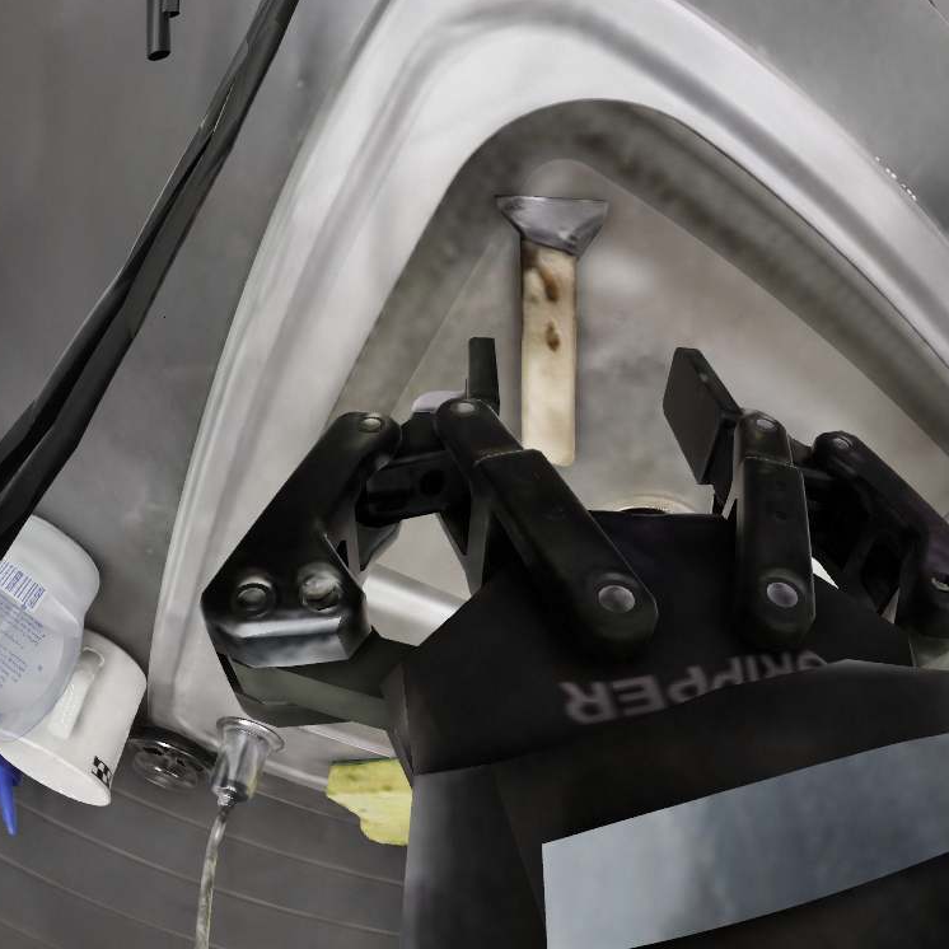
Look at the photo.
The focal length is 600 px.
how far forward must the claw go to be level with the utensil at (550, 266)
[inches] Digits only.
Answer: 5.3
How much further along its pointing direction must the tool tip go to reach the level of the point at (550, 135), in inches? Digits only.
Answer: 5.6
Would moving the gripper 2.2 in in its pointing direction leave it still before the point at (93, 32)?
Answer: No
how much further does the gripper need to advance to be level with the point at (435, 9)
[inches] Digits only.
Answer: 0.5
left or right for the point at (435, 9)
Answer: left
